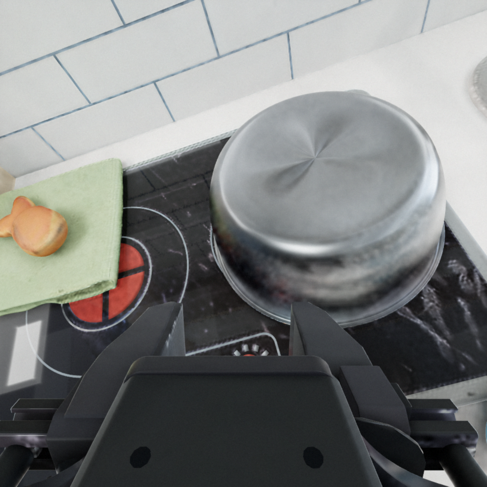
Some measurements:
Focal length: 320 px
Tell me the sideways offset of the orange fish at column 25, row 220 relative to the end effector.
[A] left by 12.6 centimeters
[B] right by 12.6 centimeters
A
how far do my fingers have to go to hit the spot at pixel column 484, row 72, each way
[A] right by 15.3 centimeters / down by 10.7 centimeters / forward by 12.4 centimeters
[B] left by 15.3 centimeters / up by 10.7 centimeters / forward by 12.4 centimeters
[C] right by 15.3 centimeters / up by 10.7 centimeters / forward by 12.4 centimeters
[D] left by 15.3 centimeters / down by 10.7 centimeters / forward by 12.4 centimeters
C
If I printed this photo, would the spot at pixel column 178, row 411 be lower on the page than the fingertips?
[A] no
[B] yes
B
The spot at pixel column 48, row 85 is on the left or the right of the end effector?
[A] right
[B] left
B
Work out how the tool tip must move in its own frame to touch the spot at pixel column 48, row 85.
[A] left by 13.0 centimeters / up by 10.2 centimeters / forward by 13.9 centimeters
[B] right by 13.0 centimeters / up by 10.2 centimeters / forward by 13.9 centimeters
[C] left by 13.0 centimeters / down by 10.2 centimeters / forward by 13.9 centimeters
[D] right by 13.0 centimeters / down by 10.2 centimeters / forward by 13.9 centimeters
A
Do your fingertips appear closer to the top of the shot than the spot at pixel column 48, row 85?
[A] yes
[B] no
B
